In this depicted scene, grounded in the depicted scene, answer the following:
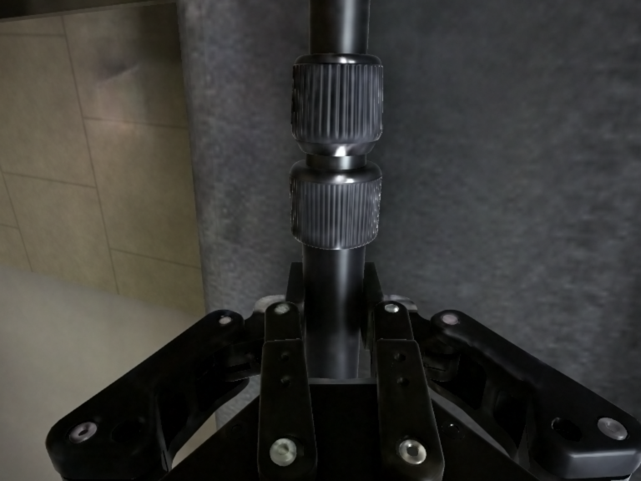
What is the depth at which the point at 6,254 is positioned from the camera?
1.05 m

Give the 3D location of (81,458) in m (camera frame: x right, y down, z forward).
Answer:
(-0.050, 0.045, 0.077)

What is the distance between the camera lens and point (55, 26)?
2.368 ft

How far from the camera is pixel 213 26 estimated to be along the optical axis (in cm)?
16.1

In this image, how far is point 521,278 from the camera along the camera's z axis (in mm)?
167

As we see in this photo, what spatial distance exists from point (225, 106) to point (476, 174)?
0.383 ft

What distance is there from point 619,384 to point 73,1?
798mm

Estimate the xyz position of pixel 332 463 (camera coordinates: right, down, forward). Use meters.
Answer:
(0.003, 0.047, 0.077)

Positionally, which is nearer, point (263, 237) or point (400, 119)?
point (400, 119)

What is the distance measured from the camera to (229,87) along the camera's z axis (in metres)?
0.17

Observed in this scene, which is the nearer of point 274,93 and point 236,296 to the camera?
point 274,93

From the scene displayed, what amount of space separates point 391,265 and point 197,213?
111 mm

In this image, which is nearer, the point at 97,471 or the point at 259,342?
the point at 97,471

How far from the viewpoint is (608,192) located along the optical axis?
0.476 ft

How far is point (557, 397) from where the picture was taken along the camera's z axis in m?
0.09

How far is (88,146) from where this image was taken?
0.81 m

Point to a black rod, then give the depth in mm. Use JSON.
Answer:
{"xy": [328, 82], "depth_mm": 109}

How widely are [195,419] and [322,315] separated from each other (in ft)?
0.18
